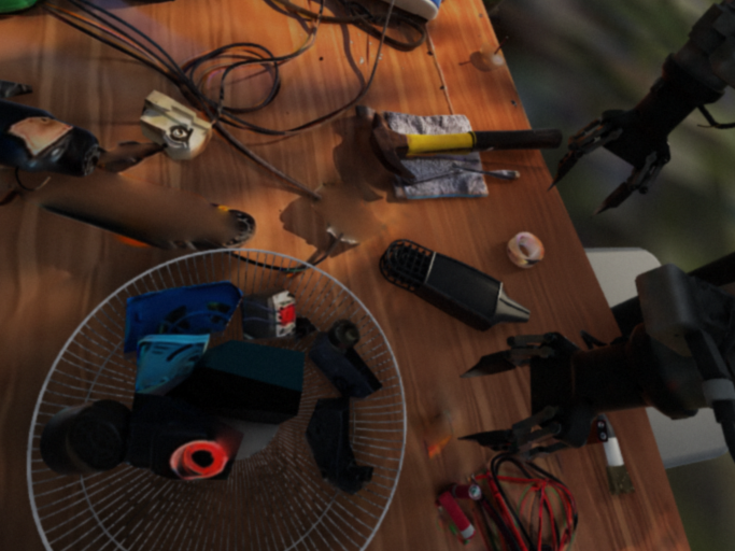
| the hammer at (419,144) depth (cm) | 69.5 |
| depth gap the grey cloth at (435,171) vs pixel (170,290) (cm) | 21.7 |
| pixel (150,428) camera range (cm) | 40.1 |
